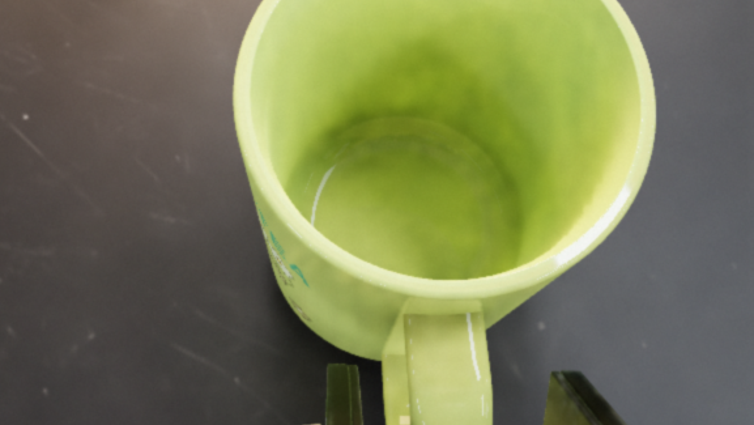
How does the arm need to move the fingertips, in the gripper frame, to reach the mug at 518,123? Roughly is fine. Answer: 1 in to the right; 2 in up; 2 in forward
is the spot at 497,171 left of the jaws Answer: no
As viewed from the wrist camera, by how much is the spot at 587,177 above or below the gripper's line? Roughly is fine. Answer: 2 in up
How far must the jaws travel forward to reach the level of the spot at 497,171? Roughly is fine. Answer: 3 in
